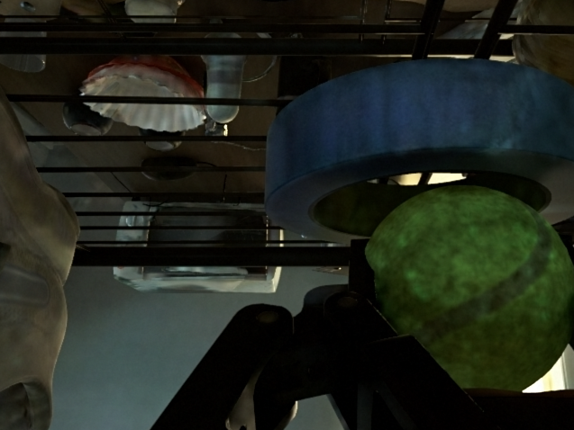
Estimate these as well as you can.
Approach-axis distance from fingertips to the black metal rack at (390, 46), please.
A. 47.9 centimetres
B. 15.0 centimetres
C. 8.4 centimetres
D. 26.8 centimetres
D. 26.8 centimetres

